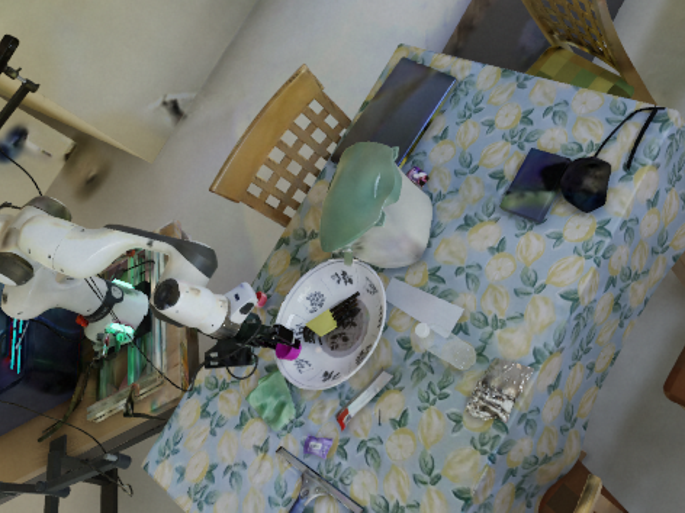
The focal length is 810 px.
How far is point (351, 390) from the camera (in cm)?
189.7
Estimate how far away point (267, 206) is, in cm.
226.9
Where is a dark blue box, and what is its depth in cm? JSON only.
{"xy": [543, 183], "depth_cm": 185.3}
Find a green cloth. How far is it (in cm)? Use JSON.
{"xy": [267, 390], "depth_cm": 200.2}
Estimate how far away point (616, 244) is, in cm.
175.8
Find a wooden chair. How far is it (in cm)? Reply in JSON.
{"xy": [266, 135], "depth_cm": 224.0}
